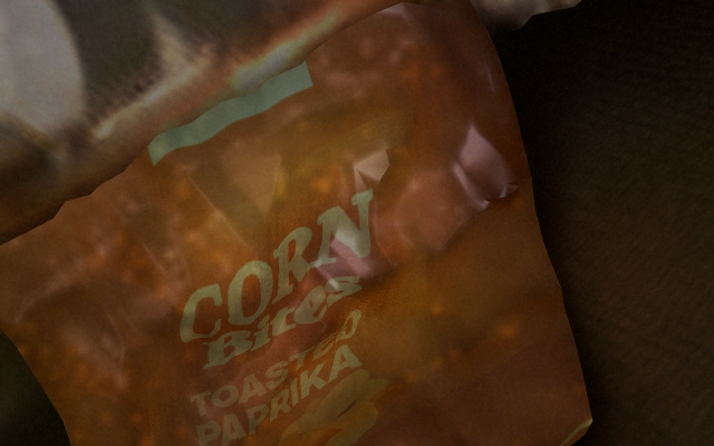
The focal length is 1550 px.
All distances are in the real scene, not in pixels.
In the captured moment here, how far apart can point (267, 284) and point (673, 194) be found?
0.100 m

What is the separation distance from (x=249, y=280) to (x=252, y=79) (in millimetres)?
50

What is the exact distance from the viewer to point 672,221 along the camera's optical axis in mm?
352

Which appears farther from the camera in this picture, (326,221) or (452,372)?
(326,221)

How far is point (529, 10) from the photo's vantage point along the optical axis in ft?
1.265

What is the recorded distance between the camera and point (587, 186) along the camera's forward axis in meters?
0.382

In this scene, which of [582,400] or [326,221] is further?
[326,221]

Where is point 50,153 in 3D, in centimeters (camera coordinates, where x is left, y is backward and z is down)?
(7.8, -39.4, -1.8)

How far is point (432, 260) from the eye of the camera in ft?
1.207

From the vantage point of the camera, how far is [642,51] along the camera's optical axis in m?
0.410

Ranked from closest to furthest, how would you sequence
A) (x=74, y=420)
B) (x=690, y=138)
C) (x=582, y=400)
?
(x=582, y=400), (x=690, y=138), (x=74, y=420)

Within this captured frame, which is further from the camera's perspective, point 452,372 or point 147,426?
point 147,426

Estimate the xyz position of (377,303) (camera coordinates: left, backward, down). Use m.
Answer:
(-0.005, -0.365, 0.019)

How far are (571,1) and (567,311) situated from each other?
83 millimetres

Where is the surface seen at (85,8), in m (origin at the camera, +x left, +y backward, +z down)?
(0.066, -0.380, -0.053)

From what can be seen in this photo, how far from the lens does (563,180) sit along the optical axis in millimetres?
390

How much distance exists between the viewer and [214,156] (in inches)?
15.20

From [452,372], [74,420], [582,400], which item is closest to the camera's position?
[582,400]

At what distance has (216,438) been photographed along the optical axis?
37.5 centimetres

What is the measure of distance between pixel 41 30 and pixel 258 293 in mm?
84

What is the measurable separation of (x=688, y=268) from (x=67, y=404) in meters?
0.163

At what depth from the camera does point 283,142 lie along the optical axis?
0.382 m

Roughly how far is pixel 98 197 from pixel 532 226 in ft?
0.364
